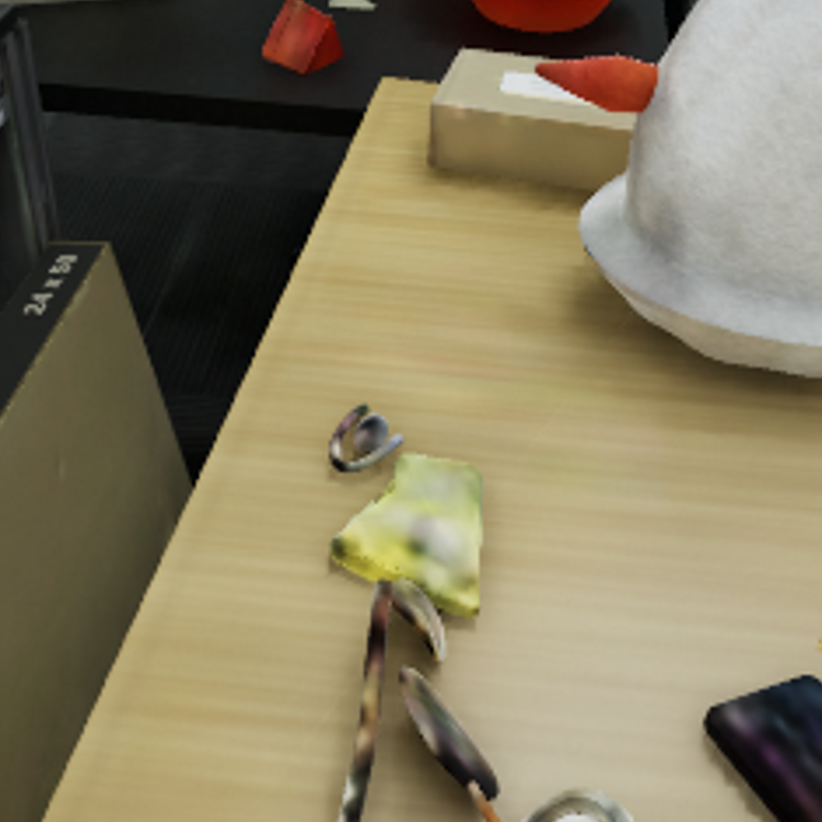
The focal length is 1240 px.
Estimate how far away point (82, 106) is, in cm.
88.4
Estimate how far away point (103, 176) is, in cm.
226.0
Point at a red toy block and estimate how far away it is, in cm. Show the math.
Location: (306, 26)
Edges: (272, 23), (335, 59)
Apparent size = √((335 - 272)² + (59 - 23)²) = 73 px
Actual size ≈ 5.1 cm
Depth = focal length × actual size / apparent size = 1240 × 5.1 / 73 = 86.6 cm
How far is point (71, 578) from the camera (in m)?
0.804
